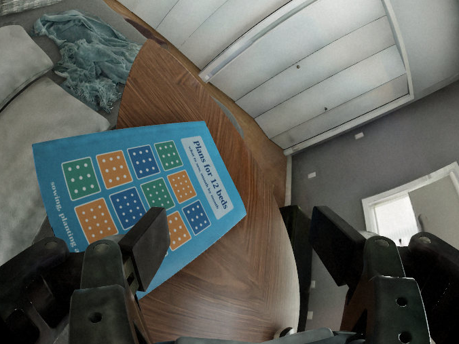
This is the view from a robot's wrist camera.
The end effector points straight at the surface at <218, 270> after shifting 2.3 cm left and 14.7 cm down.
The end effector points straight at the surface at <286, 303> after shifting 11.4 cm right and 31.6 cm down.
The distance separating the surface at <243, 174> from the fingertips is 28.2 cm.
Moving straight along its axis, the tool tip reaches the level of the surface at <286, 303> after 18.4 cm.
